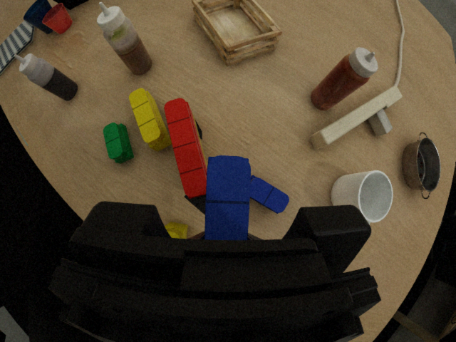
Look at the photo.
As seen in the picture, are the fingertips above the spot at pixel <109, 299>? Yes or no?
yes
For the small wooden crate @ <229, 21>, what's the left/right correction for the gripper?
right 0.009 m
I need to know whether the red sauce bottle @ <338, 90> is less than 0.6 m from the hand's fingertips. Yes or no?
yes
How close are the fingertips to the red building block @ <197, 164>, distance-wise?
around 0.101 m
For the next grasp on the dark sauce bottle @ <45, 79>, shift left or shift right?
left
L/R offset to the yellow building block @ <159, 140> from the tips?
left 0.096 m
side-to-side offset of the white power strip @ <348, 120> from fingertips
right 0.208 m
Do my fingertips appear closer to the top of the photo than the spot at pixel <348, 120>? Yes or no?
no
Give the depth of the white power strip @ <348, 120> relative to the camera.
around 0.291 m
